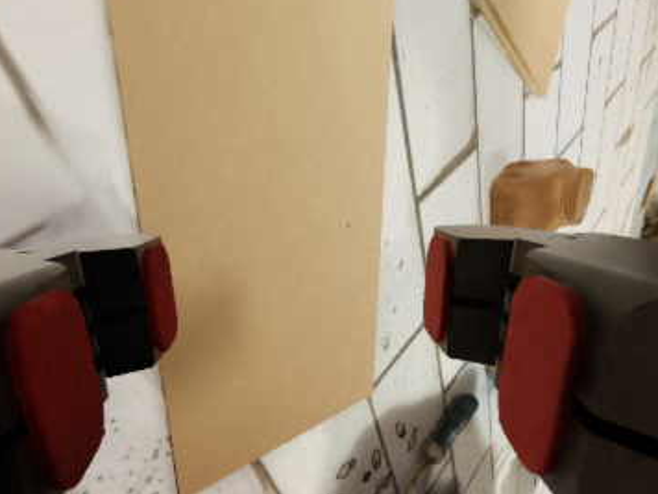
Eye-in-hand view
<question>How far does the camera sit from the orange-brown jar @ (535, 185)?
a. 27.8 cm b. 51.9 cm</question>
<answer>b</answer>
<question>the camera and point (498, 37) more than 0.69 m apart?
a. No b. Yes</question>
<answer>a</answer>
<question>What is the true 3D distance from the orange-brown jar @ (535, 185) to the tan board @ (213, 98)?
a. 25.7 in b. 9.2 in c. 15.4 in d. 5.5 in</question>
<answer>c</answer>
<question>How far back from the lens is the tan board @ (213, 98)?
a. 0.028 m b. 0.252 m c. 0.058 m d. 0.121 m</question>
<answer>b</answer>
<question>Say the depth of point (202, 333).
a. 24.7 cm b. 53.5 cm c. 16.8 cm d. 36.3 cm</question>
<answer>a</answer>
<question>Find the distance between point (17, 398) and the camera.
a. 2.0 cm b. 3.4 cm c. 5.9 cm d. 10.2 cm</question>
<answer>c</answer>
